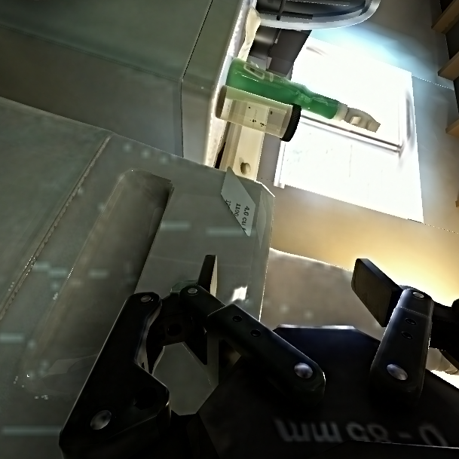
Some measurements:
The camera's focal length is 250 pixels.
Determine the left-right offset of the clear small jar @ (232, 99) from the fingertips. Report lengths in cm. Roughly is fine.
left 4 centimeters
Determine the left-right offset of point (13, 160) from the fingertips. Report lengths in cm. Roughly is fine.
left 19 centimeters
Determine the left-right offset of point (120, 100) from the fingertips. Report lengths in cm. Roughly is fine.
left 18 centimeters
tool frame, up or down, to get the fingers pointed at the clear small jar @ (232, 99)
up
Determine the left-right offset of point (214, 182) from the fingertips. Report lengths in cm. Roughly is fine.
left 5 centimeters
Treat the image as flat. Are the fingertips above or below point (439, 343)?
above
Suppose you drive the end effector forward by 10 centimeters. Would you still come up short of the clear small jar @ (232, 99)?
yep
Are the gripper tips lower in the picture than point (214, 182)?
yep
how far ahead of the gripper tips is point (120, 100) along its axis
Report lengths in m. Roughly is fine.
approx. 0.19 meters
